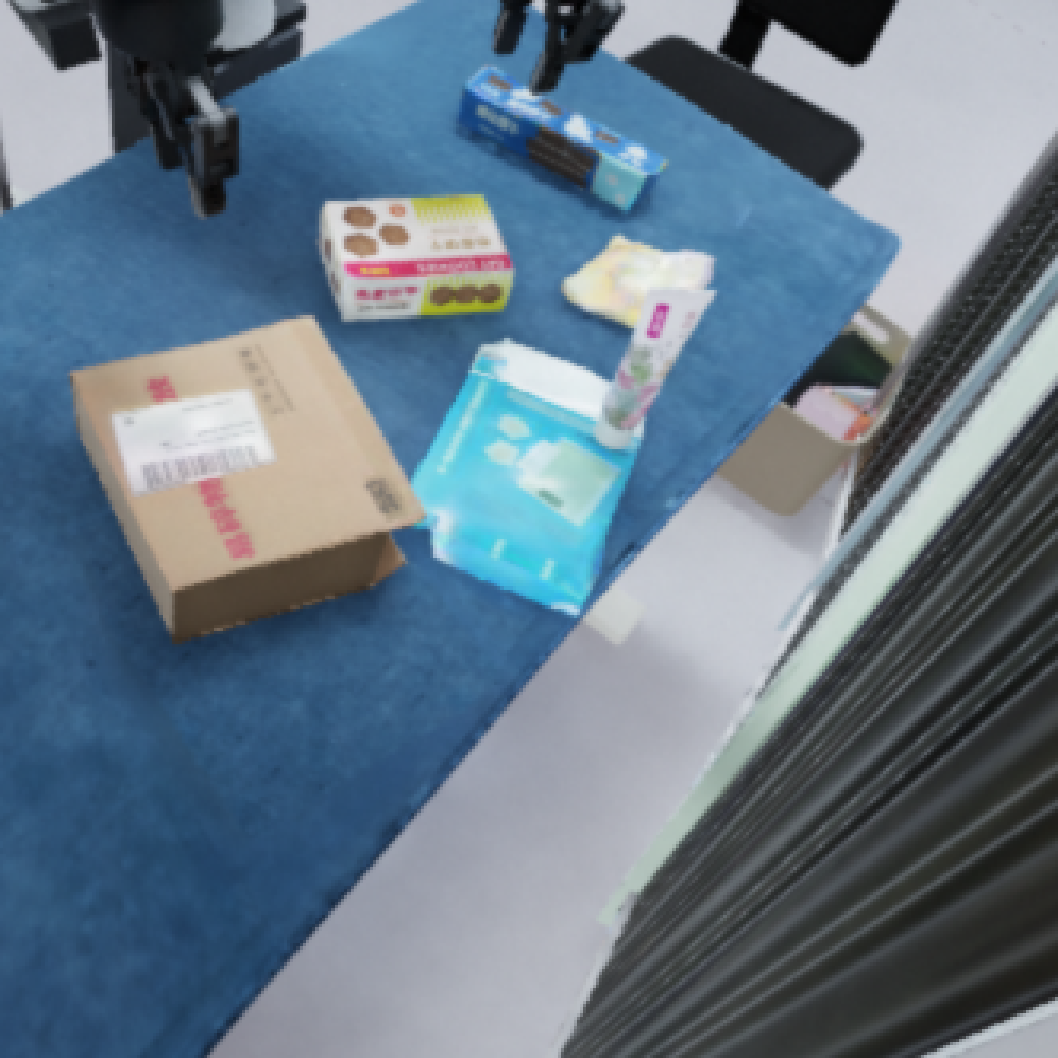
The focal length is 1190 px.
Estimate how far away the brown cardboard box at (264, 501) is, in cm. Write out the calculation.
Real size ≈ 21.3 cm
Edges: (193, 344), (312, 605)
Size in pixels = √((312 − 193)² + (605 − 344)²) = 287 px
Distance = focal length × real size / size in pixels = 1190 × 21.3 / 287 = 88.3 cm
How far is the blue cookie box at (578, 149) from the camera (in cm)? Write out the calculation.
Real size ≈ 21.2 cm
Edges: (462, 88), (650, 187)
Size in pixels = √((650 − 462)² + (187 − 88)²) = 212 px
Distance = focal length × real size / size in pixels = 1190 × 21.2 / 212 = 119.0 cm
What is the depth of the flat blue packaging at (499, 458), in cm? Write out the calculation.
Real size ≈ 15.8 cm
Edges: (437, 432), (614, 508)
Size in pixels = √((614 − 437)² + (508 − 432)²) = 193 px
Distance = focal length × real size / size in pixels = 1190 × 15.8 / 193 = 97.4 cm
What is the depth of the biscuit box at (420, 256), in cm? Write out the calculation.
Real size ≈ 16.0 cm
Edges: (322, 262), (506, 252)
Size in pixels = √((506 − 322)² + (262 − 252)²) = 184 px
Distance = focal length × real size / size in pixels = 1190 × 16.0 / 184 = 103.5 cm
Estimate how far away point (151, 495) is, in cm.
79.1
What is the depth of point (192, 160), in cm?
75.0
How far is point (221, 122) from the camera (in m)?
0.702
